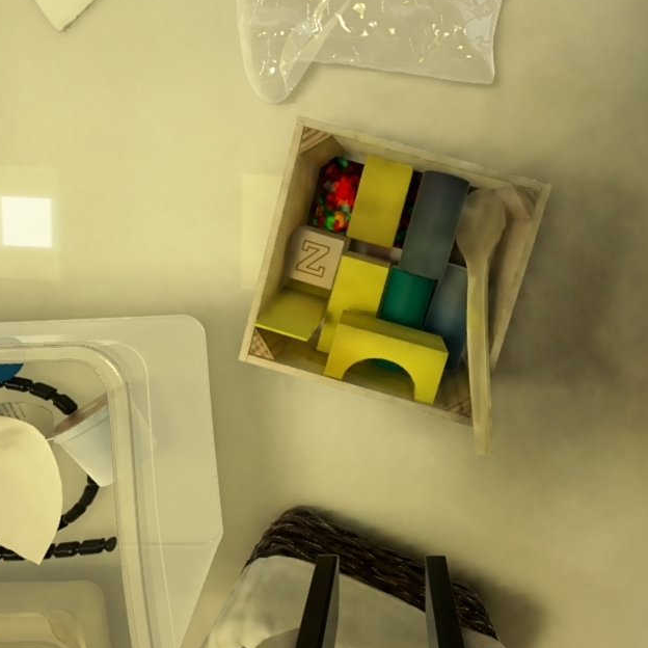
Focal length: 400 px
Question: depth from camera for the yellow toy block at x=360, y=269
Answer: 9.1 inches.

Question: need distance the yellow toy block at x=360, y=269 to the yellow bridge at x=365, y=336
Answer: 1.7 inches.

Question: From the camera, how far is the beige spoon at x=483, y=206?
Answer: 8.9 inches.

